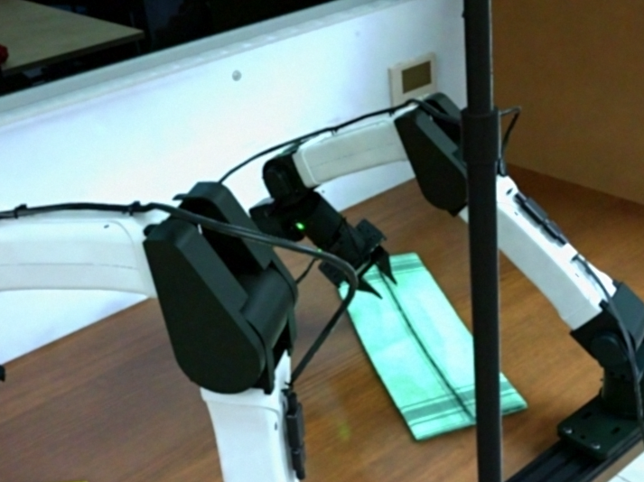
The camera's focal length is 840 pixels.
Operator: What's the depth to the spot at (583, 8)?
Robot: 151.2 cm
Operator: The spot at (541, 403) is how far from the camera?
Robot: 110.1 cm
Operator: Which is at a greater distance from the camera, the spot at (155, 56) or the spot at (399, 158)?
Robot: the spot at (155, 56)
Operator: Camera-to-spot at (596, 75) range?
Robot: 154.3 cm
